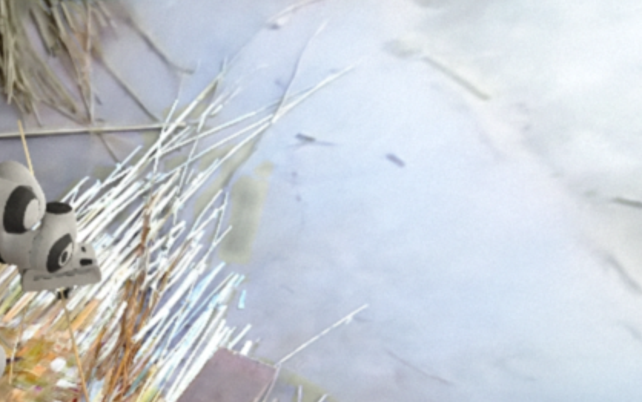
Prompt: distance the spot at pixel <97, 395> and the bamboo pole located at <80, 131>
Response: Roughly 120 cm in a straight line.

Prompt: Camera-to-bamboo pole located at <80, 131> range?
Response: Looks like 391 cm.

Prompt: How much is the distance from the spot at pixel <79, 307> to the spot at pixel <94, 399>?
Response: Roughly 35 cm in a straight line.

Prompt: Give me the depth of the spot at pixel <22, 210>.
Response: 248 cm or so.

